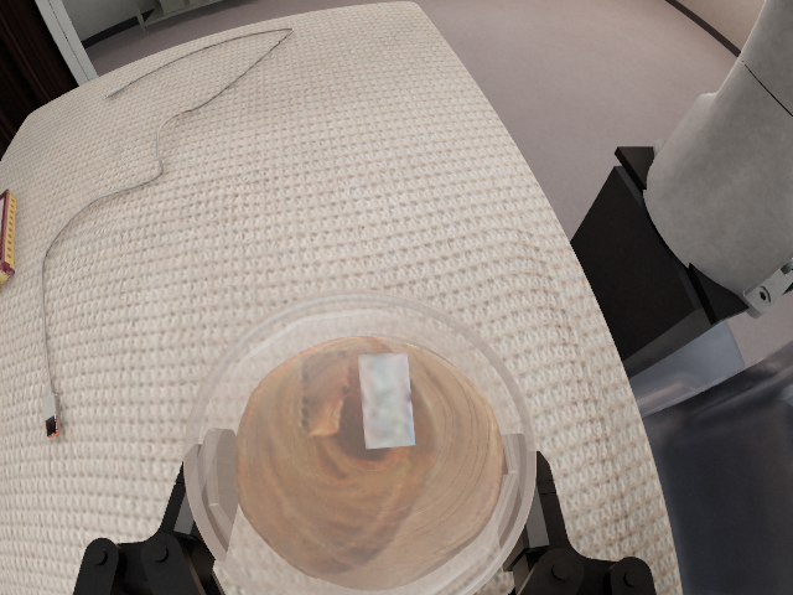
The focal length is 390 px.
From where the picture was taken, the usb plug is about seven inches away.
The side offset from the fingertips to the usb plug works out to nine inches left.
